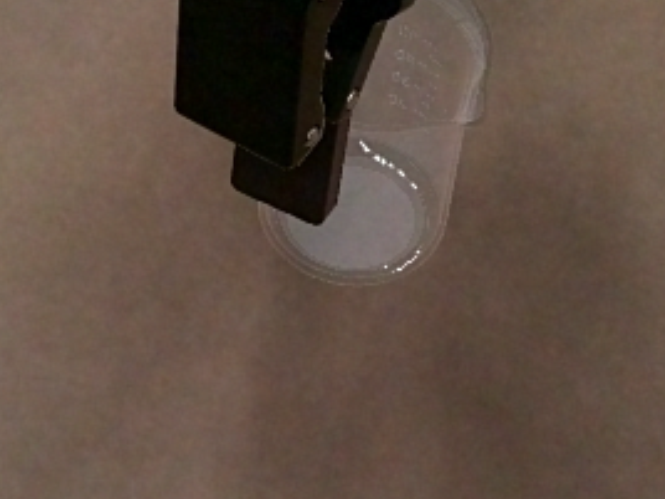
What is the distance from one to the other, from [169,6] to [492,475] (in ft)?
0.49

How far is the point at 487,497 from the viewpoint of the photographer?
77.7 centimetres

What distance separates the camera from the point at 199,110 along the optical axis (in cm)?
69.7

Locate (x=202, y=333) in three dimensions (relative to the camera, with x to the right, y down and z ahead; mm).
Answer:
(-29, 19, 797)

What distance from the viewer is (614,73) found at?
2.800 feet

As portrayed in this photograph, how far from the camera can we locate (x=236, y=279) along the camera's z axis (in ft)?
2.65

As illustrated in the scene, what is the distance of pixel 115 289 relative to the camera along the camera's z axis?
0.80 meters

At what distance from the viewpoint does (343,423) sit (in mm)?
786

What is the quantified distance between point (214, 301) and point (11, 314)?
0.150 feet

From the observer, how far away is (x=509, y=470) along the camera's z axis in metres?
0.78

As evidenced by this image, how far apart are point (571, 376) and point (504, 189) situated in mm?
54

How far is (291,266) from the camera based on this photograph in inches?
31.90

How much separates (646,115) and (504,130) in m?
0.04

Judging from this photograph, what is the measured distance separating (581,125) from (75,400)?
5.67 inches

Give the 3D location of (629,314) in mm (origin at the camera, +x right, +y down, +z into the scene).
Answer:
(67, 15, 811)

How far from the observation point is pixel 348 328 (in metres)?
0.80

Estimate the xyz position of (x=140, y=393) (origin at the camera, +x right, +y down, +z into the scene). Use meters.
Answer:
(-0.042, 0.032, 0.786)
